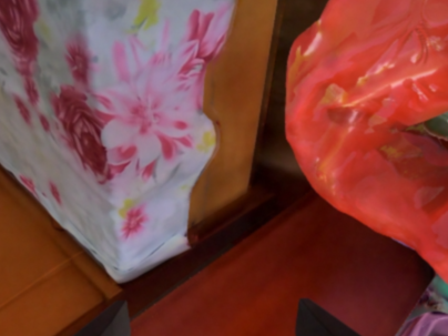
Query: Along the approach vector, what's the offset from the TCP to the spot at pixel 383,56? Roughly is fine.
Result: About 13in.
Query: does the tool need to go right to center on the spot at pixel 395,107
Return a boolean.
Result: True
Query: Which way is the spot at pixel 382,52 from the hand, and how far along each of the hand's axes? Roughly is fine.
Result: 7in to the right, 2in up and 13in forward in the hand's frame.
Query: Is the spot at pixel 395,107 still farther away than 30in along the line the tool tip is pointing? Return a boolean.
Result: False
Query: What's the sideways correction so the jaws line up with the spot at pixel 383,56? Roughly is fine.
Result: I'd say 8in to the right.
Query: To center the gripper's aim on the spot at pixel 383,56, which vertical direction in the camera picture?
Result: Up, in its own frame.
